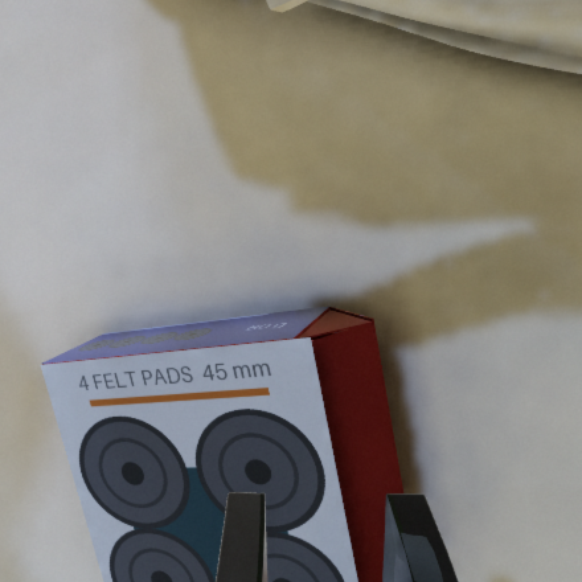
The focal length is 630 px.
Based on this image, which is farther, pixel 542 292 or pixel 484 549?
pixel 484 549

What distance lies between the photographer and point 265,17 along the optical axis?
0.723 ft

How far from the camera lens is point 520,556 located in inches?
9.18

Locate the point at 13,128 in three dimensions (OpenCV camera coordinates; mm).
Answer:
(-117, -68, 268)

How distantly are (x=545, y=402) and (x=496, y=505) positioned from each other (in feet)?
0.147

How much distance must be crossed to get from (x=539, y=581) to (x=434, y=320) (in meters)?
0.106

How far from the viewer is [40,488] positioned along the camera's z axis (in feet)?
1.029

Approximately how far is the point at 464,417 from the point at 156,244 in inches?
5.38

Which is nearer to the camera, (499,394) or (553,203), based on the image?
(553,203)

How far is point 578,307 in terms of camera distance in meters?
0.207

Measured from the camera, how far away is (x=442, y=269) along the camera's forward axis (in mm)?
219

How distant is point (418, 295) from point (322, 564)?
0.323 feet

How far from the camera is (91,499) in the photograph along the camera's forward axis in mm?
245

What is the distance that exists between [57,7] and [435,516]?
245 mm

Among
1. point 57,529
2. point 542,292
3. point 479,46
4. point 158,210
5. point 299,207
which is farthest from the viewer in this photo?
point 57,529

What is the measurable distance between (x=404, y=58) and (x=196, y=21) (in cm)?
7.7

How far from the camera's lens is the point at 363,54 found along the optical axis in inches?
8.34

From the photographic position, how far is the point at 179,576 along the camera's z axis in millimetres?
239

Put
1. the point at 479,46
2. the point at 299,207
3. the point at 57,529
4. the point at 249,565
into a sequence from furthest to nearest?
the point at 57,529
the point at 299,207
the point at 479,46
the point at 249,565

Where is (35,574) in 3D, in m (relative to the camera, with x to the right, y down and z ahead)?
(-0.136, 0.150, 0.330)

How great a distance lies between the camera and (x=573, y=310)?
0.207 meters

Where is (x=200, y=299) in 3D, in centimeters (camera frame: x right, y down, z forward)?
(-3.7, 0.4, 25.6)

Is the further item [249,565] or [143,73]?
[143,73]
